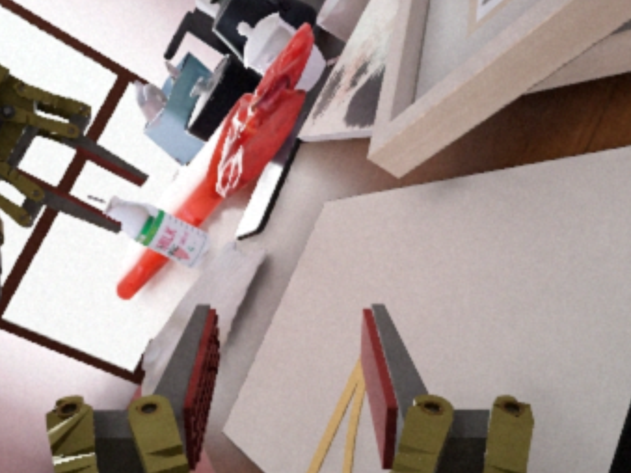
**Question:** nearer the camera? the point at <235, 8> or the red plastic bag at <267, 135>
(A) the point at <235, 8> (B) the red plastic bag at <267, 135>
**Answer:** (B) the red plastic bag at <267, 135>

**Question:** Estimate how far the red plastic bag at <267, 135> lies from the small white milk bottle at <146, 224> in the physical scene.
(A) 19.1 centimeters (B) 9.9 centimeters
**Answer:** (A) 19.1 centimeters

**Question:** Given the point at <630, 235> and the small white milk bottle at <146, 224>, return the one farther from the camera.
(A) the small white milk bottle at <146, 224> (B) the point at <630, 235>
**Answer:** (A) the small white milk bottle at <146, 224>

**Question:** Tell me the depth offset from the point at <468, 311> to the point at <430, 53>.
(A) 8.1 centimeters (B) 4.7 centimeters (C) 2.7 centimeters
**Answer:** (A) 8.1 centimeters

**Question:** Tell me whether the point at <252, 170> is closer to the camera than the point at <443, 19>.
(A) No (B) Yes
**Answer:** (A) No

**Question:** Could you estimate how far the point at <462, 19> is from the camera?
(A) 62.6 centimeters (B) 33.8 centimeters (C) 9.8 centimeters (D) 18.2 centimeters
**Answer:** (B) 33.8 centimeters

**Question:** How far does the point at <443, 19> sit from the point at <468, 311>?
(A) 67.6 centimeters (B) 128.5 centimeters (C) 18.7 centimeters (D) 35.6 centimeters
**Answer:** (C) 18.7 centimeters

